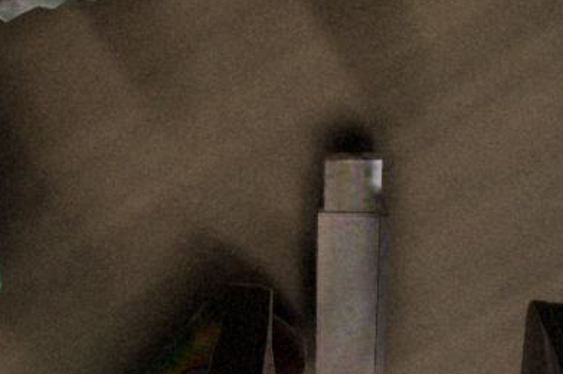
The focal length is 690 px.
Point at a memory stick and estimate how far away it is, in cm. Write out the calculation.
Pixel: (344, 294)
Endpoints: (315, 271), (387, 273)
Size in the image = √((387 - 315)² + (273 - 271)²) = 72 px
Actual size ≈ 1.5 cm
Depth = focal length · actual size / size in the image = 690 · 1.5 / 72 = 14.4 cm
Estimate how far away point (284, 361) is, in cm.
14.0
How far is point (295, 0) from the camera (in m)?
0.138
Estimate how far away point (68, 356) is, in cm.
15.5
